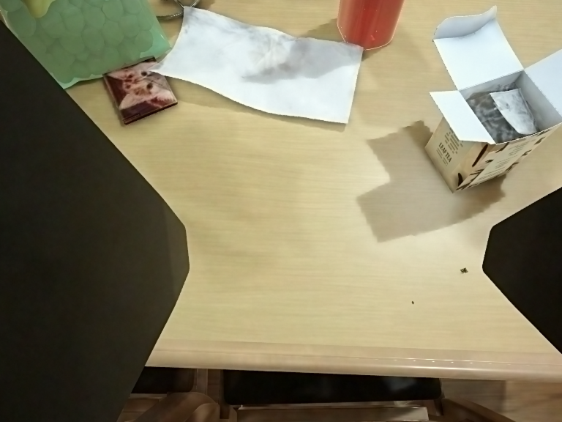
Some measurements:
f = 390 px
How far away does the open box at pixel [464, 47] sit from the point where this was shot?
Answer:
Approximately 419mm.
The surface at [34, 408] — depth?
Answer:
I'd say 39mm.
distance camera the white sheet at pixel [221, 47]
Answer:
I'd estimate 569mm.
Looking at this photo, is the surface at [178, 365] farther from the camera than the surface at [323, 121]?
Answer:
No
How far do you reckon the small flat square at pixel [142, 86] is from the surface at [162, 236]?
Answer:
I get 517mm.
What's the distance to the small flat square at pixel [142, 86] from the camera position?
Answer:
Estimated at 532mm.
